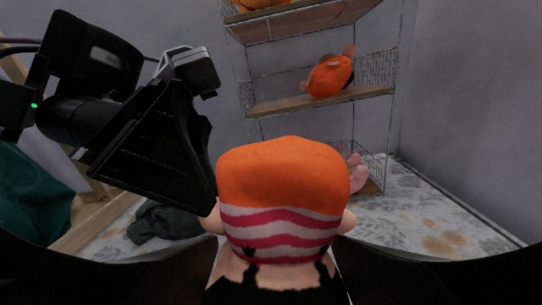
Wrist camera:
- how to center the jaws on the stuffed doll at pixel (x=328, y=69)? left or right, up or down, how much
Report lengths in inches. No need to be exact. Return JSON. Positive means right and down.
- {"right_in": 4, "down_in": -4}
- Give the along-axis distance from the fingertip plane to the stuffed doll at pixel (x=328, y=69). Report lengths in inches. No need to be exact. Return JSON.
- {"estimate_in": 11}
